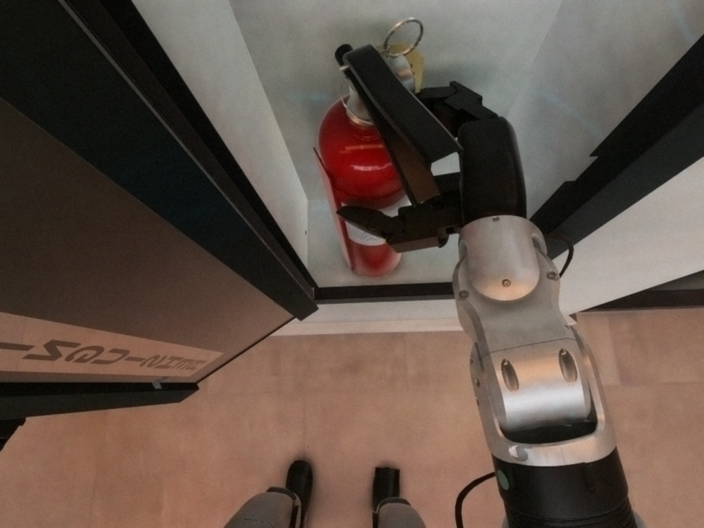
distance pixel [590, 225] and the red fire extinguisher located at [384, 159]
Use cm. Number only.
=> 16.3
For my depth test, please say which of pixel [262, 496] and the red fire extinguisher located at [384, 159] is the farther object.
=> pixel [262, 496]
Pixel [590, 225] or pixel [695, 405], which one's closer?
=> pixel [590, 225]
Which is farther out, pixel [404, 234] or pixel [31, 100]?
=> pixel [404, 234]
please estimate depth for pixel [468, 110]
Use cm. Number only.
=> 28.6
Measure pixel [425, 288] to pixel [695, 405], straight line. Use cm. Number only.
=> 108.1
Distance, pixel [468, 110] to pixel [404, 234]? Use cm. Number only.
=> 9.9
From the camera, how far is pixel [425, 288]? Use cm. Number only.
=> 54.6
